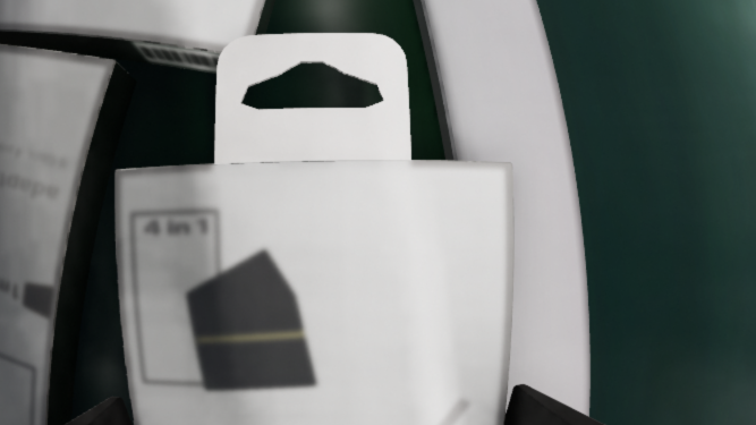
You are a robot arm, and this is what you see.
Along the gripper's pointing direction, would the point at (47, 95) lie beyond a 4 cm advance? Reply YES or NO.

NO

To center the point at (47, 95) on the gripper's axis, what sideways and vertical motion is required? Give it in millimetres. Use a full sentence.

The alignment correction needed for the point at (47, 95) in the gripper's frame is 67 mm left and 79 mm up.

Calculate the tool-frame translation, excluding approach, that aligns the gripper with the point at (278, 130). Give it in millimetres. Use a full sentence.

The alignment correction needed for the point at (278, 130) in the gripper's own frame is 7 mm left and 66 mm up.

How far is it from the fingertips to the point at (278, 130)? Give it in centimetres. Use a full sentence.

The gap between the jaw tips and the point at (278, 130) is about 6.9 cm.

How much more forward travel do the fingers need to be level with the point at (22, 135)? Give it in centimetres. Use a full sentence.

To be level with the point at (22, 135), the gripper must still advance 2.0 cm.

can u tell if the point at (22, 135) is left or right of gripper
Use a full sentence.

For alignment with the point at (22, 135), the direction of travel is left.

